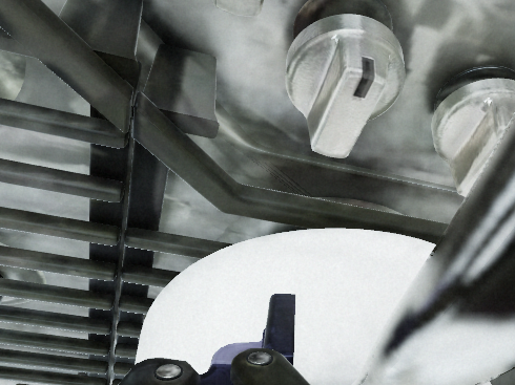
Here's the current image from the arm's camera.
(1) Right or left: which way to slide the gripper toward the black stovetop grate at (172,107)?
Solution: Left!
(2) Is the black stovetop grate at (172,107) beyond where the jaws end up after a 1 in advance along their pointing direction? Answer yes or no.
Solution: Yes
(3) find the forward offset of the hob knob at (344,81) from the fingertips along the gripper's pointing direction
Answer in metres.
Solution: Something like 0.036 m.
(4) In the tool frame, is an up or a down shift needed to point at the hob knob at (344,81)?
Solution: Move up.
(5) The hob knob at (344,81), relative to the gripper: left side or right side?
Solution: For the hob knob at (344,81), it's left.
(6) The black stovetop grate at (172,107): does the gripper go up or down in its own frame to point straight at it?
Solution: The gripper should go up.
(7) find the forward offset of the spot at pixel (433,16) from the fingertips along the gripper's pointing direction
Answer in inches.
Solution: Roughly 3.1 in.
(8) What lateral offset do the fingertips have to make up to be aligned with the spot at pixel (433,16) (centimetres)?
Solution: Maybe 2.6 cm right.
